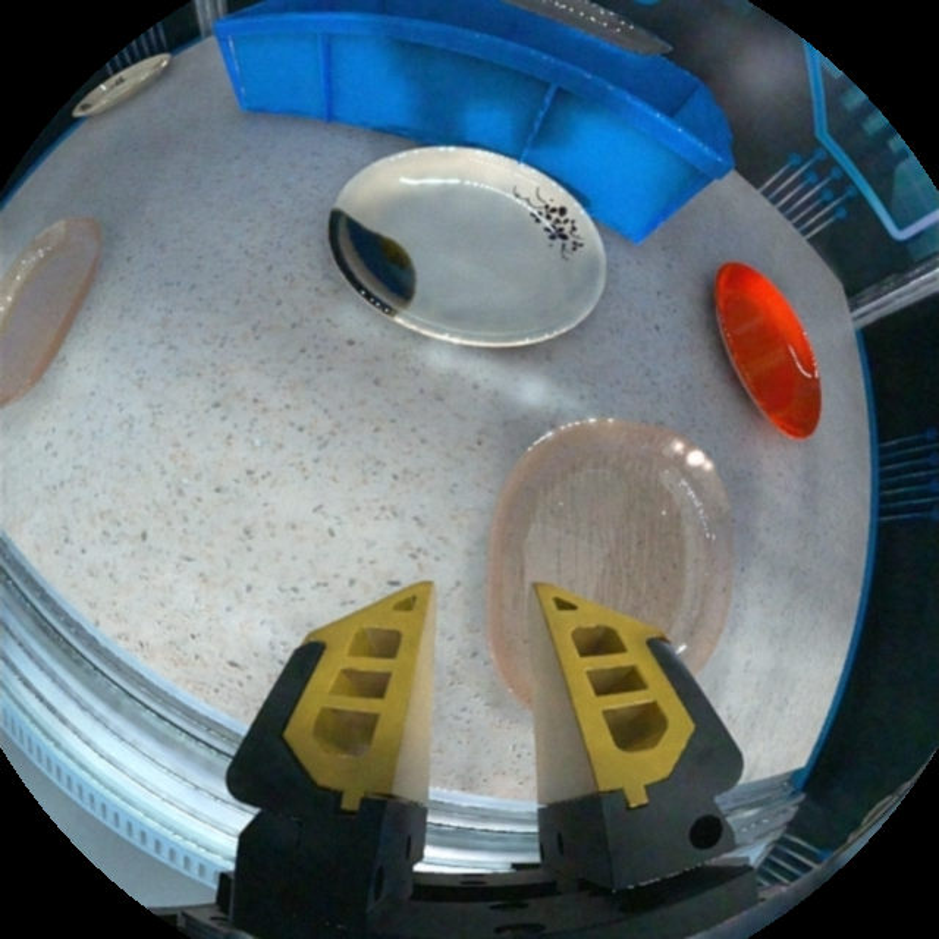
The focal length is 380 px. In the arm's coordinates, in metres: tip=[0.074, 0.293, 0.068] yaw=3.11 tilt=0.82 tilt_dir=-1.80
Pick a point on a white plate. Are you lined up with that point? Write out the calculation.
White plate: pixel (408, 217)
Going straight down, the gripper lands at: (448, 567)
Gap right in the picture ≈ -0.027 m
Gap up in the picture ≈ 0.183 m
Picture right, in the arm's axes = (cos(yaw), sin(yaw)) = (cos(3.11), sin(3.11)) = (-1.000, 0.032)
Picture up, in the arm's axes = (-sin(yaw), cos(yaw)) = (-0.032, -1.000)
Move = gap right × picture right + gap up × picture up = -0.027 × (-1.000, 0.032) + 0.183 × (-0.032, -1.000) = (0.021, -0.184) m
Target = tip + move = (0.074, 0.293) + (0.021, -0.184) = (0.095, 0.109) m
Distance to move = √(0.021² + (-0.184)²) = 0.185 m
Lined up (within 0.02 m)? 0.185 ≥ 0.02, so no
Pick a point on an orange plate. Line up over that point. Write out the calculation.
Orange plate: pixel (759, 349)
Going straight down, the gripper lands at: (448, 567)
Gap right in the picture ≈ 0.242 m
Gap up in the picture ≈ 0.147 m
Picture right, in the arm's axes = (cos(yaw), sin(yaw)) = (cos(3.11), sin(3.11)) = (-1.000, 0.032)
Picture up, in the arm's axes = (-sin(yaw), cos(yaw)) = (-0.032, -1.000)
Move = gap right × picture right + gap up × picture up = 0.242 × (-1.000, 0.032) + 0.147 × (-0.032, -1.000) = (-0.247, -0.139) m
Target = tip + move = (0.074, 0.293) + (-0.247, -0.139) = (-0.173, 0.154) m
Distance to move = √((-0.247)² + (-0.139)²) = 0.283 m
Already lined up (within 0.02 m)? 0.283 ≥ 0.02, so no
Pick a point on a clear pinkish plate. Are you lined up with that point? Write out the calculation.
Clear pinkish plate: pixel (78, 301)
Going straight down, the gripper lands at: (448, 567)
Gap right in the picture ≈ -0.223 m
Gap up in the picture ≈ 0.130 m
Picture right, in the arm's axes = (cos(yaw), sin(yaw)) = (cos(3.11), sin(3.11)) = (-1.000, 0.032)
Picture up, in the arm's axes = (-sin(yaw), cos(yaw)) = (-0.032, -1.000)
Move = gap right × picture right + gap up × picture up = -0.223 × (-1.000, 0.032) + 0.130 × (-0.032, -1.000) = (0.219, -0.137) m
Target = tip + move = (0.074, 0.293) + (0.219, -0.137) = (0.293, 0.156) m
Distance to move = √(0.219² + (-0.137)²) = 0.258 m
Lined up (within 0.02 m)? 0.258 ≥ 0.02, so no
